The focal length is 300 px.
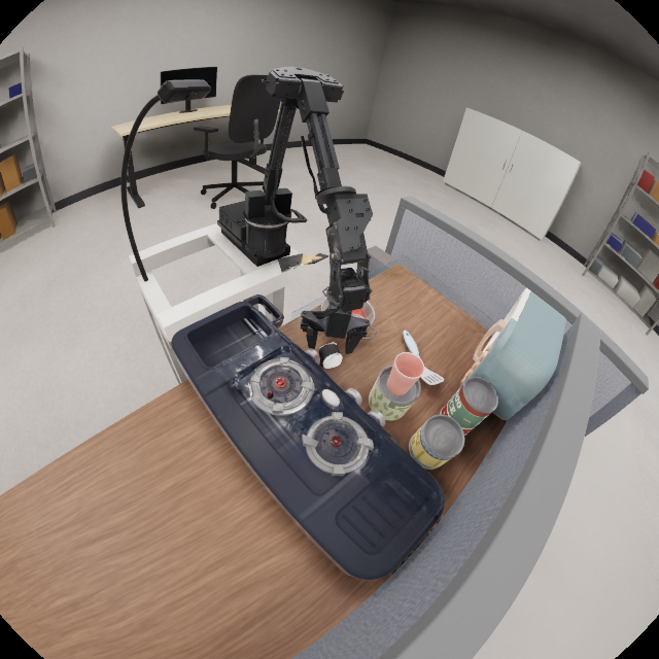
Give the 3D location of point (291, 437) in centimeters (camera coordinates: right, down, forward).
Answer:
(-4.6, 13.1, 34.8)

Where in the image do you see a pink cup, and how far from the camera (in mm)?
[409, 374], 414 mm

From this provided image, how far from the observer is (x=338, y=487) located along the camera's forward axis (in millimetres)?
309

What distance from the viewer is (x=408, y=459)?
13.46 inches

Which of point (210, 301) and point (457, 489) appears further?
point (210, 301)

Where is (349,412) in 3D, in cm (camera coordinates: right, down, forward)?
(2.6, 10.8, 38.2)

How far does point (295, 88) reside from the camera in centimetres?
30.5

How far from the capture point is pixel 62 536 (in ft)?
0.702

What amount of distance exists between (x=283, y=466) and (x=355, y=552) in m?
0.128

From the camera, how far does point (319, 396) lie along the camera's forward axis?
392 mm

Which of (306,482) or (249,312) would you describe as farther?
(249,312)

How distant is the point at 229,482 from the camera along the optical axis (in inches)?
13.11

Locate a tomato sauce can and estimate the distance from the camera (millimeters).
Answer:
[470,415], 377 millimeters

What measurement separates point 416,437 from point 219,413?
0.261 meters

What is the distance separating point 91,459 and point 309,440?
0.319m

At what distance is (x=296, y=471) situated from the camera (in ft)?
1.048

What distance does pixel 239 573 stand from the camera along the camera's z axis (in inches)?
10.11

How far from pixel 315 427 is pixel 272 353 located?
128 mm

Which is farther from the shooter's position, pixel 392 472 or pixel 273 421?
pixel 273 421

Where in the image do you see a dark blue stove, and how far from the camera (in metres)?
(328, 441), 0.346 metres
